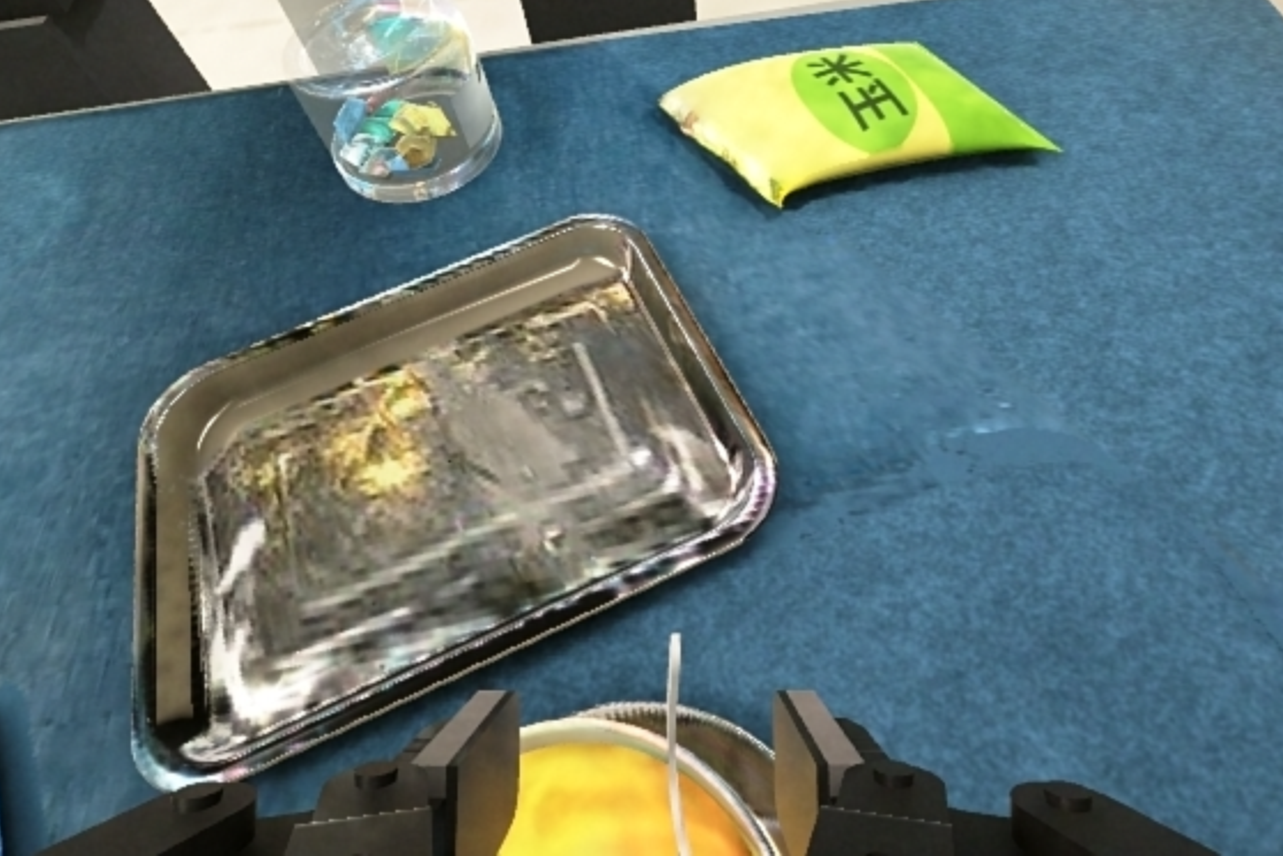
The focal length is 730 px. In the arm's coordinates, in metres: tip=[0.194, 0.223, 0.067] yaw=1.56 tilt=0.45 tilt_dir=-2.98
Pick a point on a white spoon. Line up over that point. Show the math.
White spoon: at (681, 843)
Going straight down, the gripper lands at: (670, 777)
Offset right in the image ≈ 0.001 m
Offset up in the image ≈ -0.014 m
Image right, in the arm's axes = (cos(yaw), sin(yaw)) = (cos(1.56), sin(1.56)) = (0.011, 1.000)
Image up, in the arm's axes = (-sin(yaw), cos(yaw)) = (-1.000, 0.011)
Move = offset right × image right + offset up × image up = 0.001 × (0.011, 1.000) + (-0.014) × (-1.000, 0.011) = (0.014, 0.001) m
Goal = tip + move = (0.194, 0.223) + (0.014, 0.001) = (0.208, 0.224) m
Length of the move = √(0.014² + 0.001²) = 0.014 m
Lined up before moving (within 0.02 m)? 0.014 < 0.02, so yes
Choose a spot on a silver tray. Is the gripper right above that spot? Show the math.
Silver tray: at (297, 442)
Going straight down, the gripper lands at: (670, 777)
Offset right in the image ≈ -0.184 m
Offset up in the image ≈ 0.145 m
Image right, in the arm's axes = (cos(yaw), sin(yaw)) = (cos(1.56), sin(1.56)) = (0.011, 1.000)
Image up, in the arm's axes = (-sin(yaw), cos(yaw)) = (-1.000, 0.011)
Move = offset right × image right + offset up × image up = -0.184 × (0.011, 1.000) + 0.145 × (-1.000, 0.011) = (-0.147, -0.182) m
Goal = tip + move = (0.194, 0.223) + (-0.147, -0.182) = (0.047, 0.041) m
Length of the move = √((-0.147)² + (-0.182)²) = 0.234 m
Lined up (within 0.02 m)? 0.234 ≥ 0.02, so no
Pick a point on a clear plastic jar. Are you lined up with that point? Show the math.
Clear plastic jar: at (405, 67)
Going straight down, the gripper lands at: (670, 777)
Offset right in the image ≈ -0.139 m
Offset up in the image ≈ 0.324 m
Image right, in the arm's axes = (cos(yaw), sin(yaw)) = (cos(1.56), sin(1.56)) = (0.011, 1.000)
Image up, in the arm's axes = (-sin(yaw), cos(yaw)) = (-1.000, 0.011)
Move = offset right × image right + offset up × image up = -0.139 × (0.011, 1.000) + 0.324 × (-1.000, 0.011) = (-0.326, -0.135) m
Goal = tip + move = (0.194, 0.223) + (-0.326, -0.135) = (-0.132, 0.088) m
Length of the move = √((-0.326)² + (-0.135)²) = 0.353 m
Lined up (within 0.02 m)? 0.353 ≥ 0.02, so no
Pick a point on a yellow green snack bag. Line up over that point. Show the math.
Yellow green snack bag: at (900, 100)
Going straight down, the gripper lands at: (670, 777)
Offset right in the image ≈ 0.116 m
Offset up in the image ≈ 0.321 m
Image right, in the arm's axes = (cos(yaw), sin(yaw)) = (cos(1.56), sin(1.56)) = (0.011, 1.000)
Image up, in the arm's axes = (-sin(yaw), cos(yaw)) = (-1.000, 0.011)
Move = offset right × image right + offset up × image up = 0.116 × (0.011, 1.000) + 0.321 × (-1.000, 0.011) = (-0.320, 0.120) m
Goal = tip + move = (0.194, 0.223) + (-0.320, 0.120) = (-0.126, 0.343) m
Length of the move = √((-0.320)² + 0.120²) = 0.342 m
Lined up before moving (within 0.02 m)? 0.342 ≥ 0.02, so no
